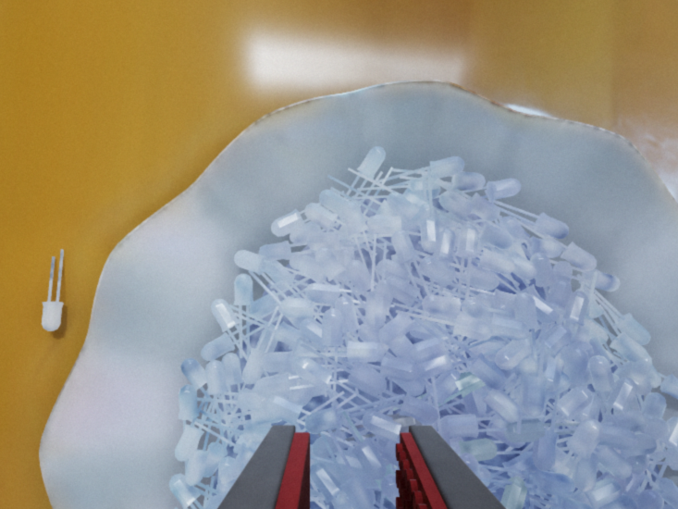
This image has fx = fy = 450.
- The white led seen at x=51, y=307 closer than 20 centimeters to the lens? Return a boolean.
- true
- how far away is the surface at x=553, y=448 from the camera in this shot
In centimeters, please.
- 10.4 centimeters from the camera.
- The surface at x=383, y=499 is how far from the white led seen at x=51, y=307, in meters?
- They're about 0.108 meters apart.
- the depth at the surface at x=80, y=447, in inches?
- I'd say 4.3 inches.
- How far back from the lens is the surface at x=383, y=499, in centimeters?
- About 10.6 centimeters.
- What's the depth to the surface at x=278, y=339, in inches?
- 4.6 inches.
